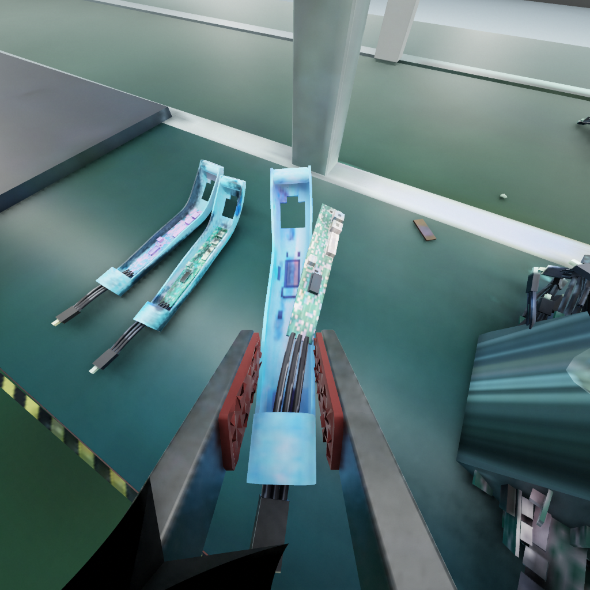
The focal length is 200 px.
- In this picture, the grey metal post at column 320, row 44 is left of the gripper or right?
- right
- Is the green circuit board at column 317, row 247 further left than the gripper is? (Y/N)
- N
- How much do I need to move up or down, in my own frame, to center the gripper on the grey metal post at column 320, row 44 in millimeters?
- 204 mm up
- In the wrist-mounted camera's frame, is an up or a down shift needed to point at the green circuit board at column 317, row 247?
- up
